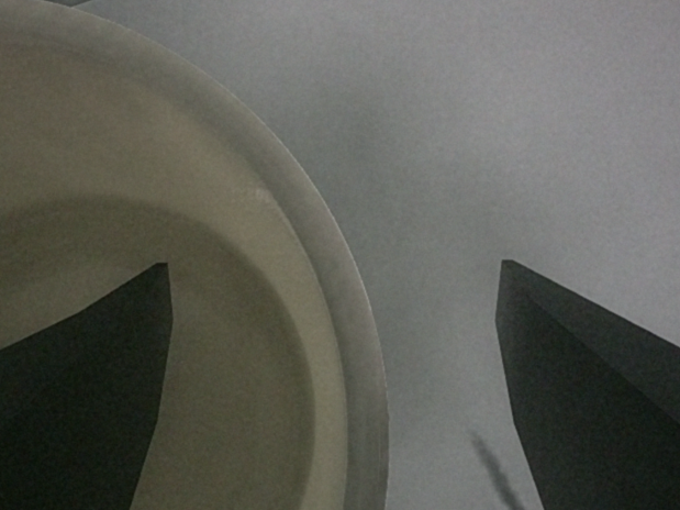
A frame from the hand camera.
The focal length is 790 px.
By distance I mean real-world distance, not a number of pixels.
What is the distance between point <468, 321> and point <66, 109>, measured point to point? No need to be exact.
10cm
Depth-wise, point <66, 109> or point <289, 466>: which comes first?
point <66, 109>
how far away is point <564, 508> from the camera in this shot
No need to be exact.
9cm
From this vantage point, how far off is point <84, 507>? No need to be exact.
8cm
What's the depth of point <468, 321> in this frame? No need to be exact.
17cm
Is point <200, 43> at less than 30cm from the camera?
yes
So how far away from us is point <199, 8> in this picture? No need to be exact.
18cm
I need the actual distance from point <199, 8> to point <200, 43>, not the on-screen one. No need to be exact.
1cm
